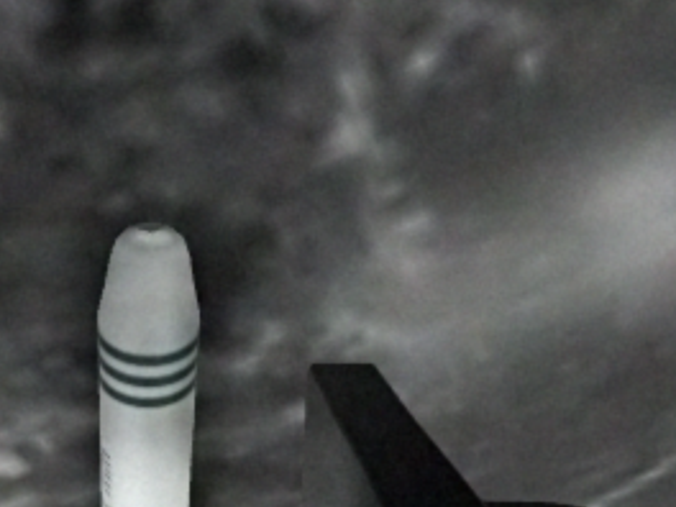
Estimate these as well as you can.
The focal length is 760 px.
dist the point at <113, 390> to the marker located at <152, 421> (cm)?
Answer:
roughly 0.6 cm
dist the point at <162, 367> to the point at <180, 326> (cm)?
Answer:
roughly 0.5 cm
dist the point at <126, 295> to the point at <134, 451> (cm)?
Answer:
roughly 2.1 cm
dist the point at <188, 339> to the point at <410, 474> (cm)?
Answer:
roughly 3.2 cm
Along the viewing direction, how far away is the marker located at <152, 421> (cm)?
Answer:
roughly 8.5 cm
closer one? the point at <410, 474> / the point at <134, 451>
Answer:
the point at <410, 474>
